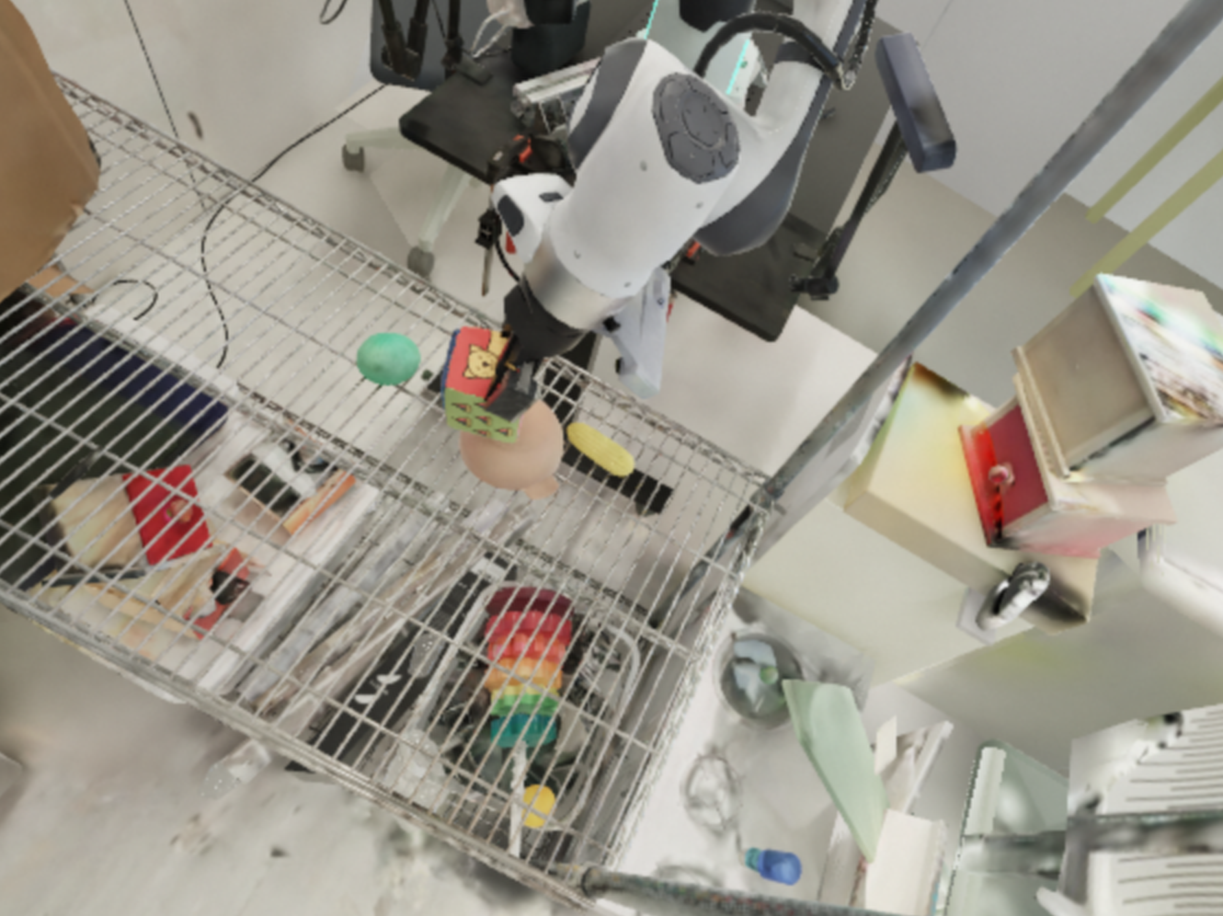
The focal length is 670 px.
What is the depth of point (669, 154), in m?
0.413
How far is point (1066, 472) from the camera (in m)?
0.734
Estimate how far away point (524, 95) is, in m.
0.949
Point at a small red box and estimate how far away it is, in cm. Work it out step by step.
Pixel: (1044, 505)
Opposite edges: (958, 425), (1109, 543)
Size in pixels = sqrt((1109 - 958)**2 + (543 - 425)**2) = 192 px
True size ~ 23.0 cm
Depth = focal length * true size / size in pixels = 670 * 23.0 / 192 = 80.3 cm
